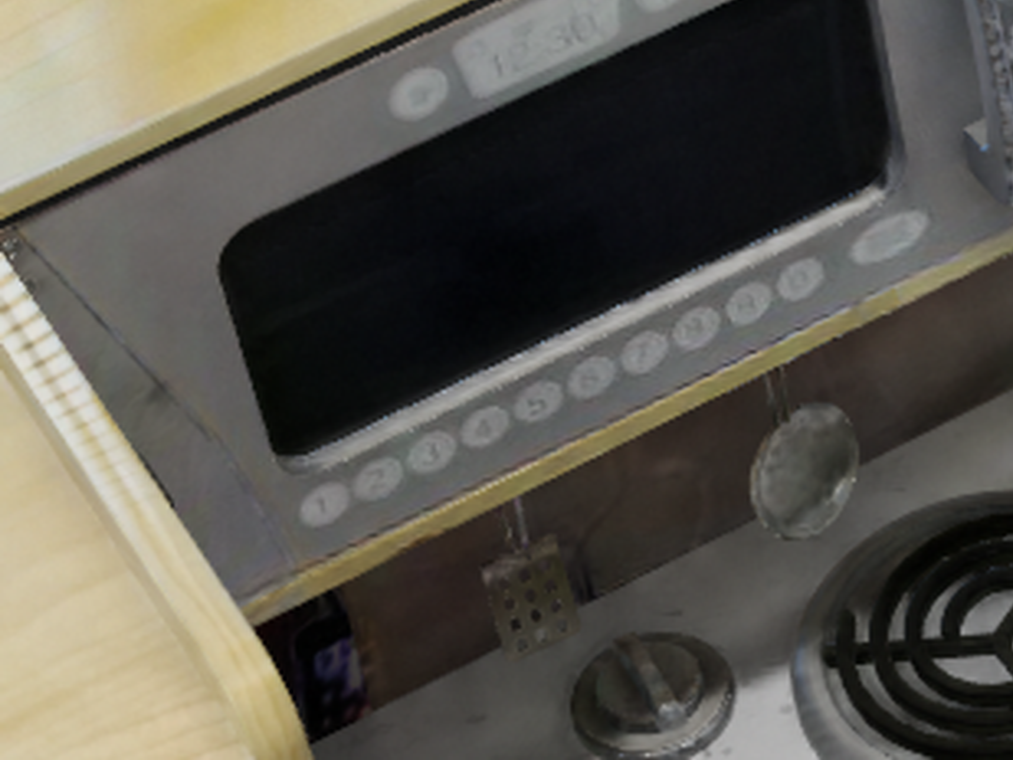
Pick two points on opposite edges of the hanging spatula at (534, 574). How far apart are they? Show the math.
Real span ≈ 2.6 cm
Edges: (485, 588), (563, 566)
Span in pixels = sqrt((563 - 485)^2 + (588 - 566)^2) = 81 px
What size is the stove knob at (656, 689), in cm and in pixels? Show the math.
Real span ≈ 3.5 cm
Edges: (600, 674), (700, 702)
Span in pixels = sqrt((700 - 600)^2 + (702 - 674)^2) = 104 px
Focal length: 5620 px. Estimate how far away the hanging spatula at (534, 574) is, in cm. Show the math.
Depth = focal length * real span / span in pixels = 5620 * 2.6 / 81 = 180.4 cm
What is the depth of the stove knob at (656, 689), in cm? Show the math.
Depth = focal length * real span / span in pixels = 5620 * 3.5 / 104 = 189.1 cm
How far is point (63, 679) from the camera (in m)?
1.267
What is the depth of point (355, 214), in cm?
149.1
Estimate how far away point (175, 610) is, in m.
1.253
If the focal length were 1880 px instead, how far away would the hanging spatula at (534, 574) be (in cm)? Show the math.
Depth = focal length * real span / span in pixels = 1880 * 2.6 / 81 = 60.3 cm
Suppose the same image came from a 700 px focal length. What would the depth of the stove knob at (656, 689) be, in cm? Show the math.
Depth = focal length * real span / span in pixels = 700 * 3.5 / 104 = 23.6 cm
